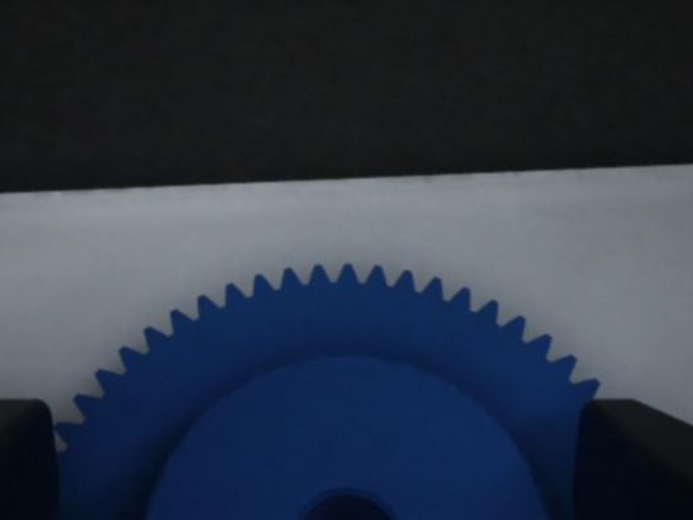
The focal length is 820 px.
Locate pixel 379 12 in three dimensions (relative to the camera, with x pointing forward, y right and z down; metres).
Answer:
(0.130, 0.005, -0.039)

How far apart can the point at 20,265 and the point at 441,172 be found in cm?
5.7

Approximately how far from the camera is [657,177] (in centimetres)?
10.7

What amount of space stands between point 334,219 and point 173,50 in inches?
1.68

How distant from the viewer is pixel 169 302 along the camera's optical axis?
9.8 centimetres

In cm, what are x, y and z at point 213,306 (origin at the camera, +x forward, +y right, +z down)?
(8.6, -1.4, 0.5)

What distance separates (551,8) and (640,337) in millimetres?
60

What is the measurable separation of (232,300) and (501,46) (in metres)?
0.065

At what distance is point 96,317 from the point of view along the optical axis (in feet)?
0.316

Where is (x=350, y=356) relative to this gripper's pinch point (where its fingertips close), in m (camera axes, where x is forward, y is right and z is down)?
(0.001, 0.003, -0.009)

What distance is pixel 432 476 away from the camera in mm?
68

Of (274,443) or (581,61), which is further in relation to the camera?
(581,61)

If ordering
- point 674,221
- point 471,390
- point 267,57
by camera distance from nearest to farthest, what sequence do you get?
point 471,390 < point 674,221 < point 267,57

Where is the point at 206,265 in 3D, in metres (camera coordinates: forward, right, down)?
(0.100, -0.017, 0.001)

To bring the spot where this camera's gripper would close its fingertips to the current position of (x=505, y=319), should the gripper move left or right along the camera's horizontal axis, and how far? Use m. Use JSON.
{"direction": "right", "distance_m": 0.021}

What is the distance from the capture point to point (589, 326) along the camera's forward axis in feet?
0.319

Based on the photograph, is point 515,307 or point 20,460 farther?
point 515,307

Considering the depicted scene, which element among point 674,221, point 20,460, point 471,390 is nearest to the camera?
point 20,460

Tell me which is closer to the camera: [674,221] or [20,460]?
[20,460]

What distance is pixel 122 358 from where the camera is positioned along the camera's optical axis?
0.083 m

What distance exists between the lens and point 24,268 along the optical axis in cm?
9.9

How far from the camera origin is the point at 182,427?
0.262 ft

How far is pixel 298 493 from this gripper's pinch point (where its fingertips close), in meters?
0.005

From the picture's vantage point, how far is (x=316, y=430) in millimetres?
69

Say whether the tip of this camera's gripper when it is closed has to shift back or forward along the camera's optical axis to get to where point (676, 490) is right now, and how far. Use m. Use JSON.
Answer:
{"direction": "back", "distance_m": 0.020}

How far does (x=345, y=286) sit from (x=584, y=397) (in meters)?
0.027
